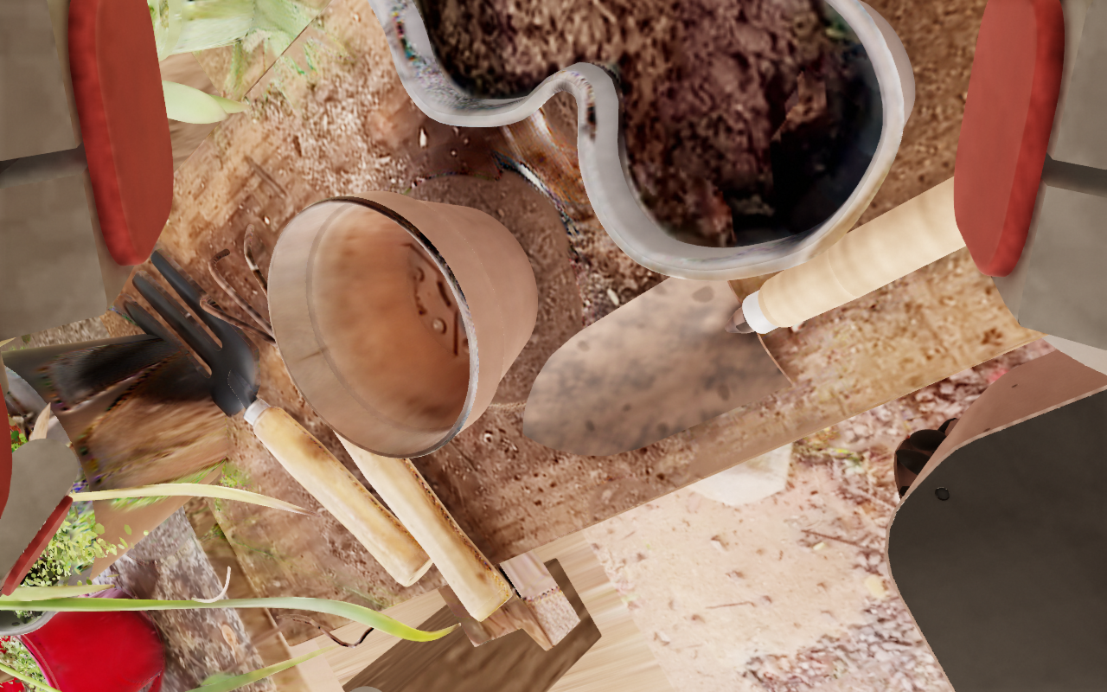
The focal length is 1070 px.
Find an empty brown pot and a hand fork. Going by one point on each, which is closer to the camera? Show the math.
Empty brown pot: at (385, 358), depth ~ 50.4 cm
Hand fork: at (243, 361), depth ~ 59.9 cm
Compare the depths: 50.4 < 59.9
Closer: empty brown pot
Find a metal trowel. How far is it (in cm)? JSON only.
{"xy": [705, 353], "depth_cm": 43.7}
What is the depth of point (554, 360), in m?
0.47
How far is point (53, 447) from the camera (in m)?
0.33
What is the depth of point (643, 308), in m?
0.44
